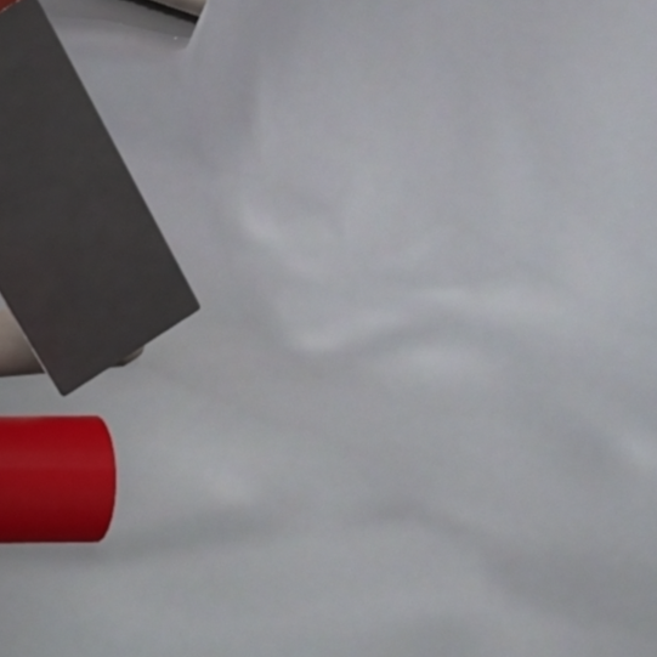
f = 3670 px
1. Depth to the spot at pixel (322, 607), please. In m, please. Return JSON.
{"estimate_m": 0.444}
2. What's the z-distance of the spot at pixel (355, 23) from the camera? In m, please. Return JSON.
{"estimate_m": 0.496}
3. Find the depth of the spot at pixel (309, 95). In m, please. Return JSON.
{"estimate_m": 0.507}
4. the depth at the spot at pixel (3, 28)? In m, please. Return JSON.
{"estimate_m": 0.414}
5. Camera distance of the spot at pixel (153, 520)? In m, please. Return JSON.
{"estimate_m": 0.451}
6. does the spot at pixel (34, 562) exceed 0.2 m in distance from the camera
Return JSON.
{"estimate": true}
